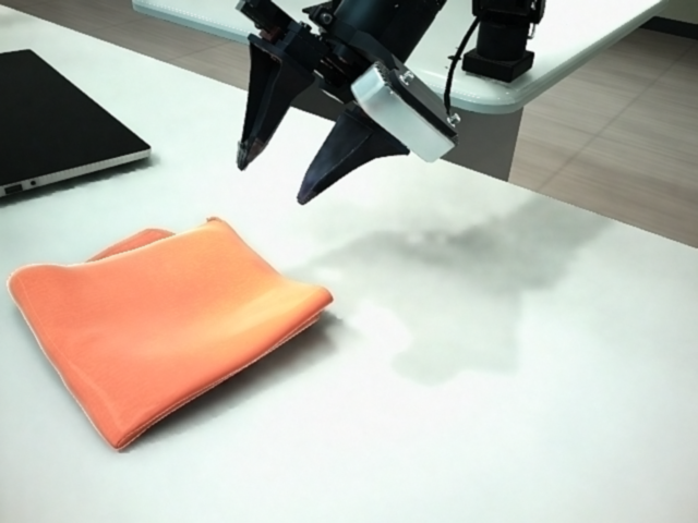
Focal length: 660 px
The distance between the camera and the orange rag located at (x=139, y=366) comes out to fourteen inches.
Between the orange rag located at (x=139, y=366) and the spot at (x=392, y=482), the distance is six inches.
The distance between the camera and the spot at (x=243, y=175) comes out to twenty-three inches.
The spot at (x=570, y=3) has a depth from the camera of forty-six inches.
